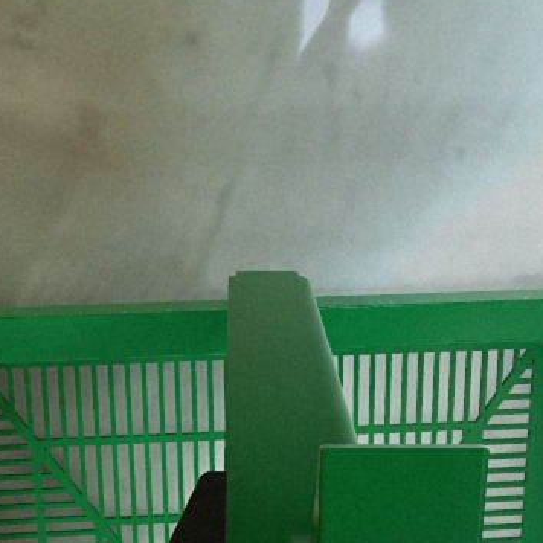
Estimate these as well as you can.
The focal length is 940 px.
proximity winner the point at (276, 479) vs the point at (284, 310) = The point at (276, 479)
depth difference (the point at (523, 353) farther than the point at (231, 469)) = 22.5 cm
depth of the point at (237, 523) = 10.6 cm
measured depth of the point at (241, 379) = 15.1 cm
